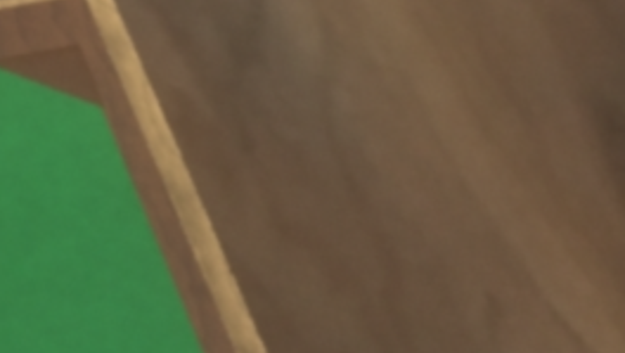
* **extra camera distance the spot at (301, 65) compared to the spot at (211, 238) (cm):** 15.6
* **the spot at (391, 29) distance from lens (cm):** 98.0
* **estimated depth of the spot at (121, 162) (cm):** 82.0
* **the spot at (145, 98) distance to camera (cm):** 84.7
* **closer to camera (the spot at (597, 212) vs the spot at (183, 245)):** spot at (183, 245)
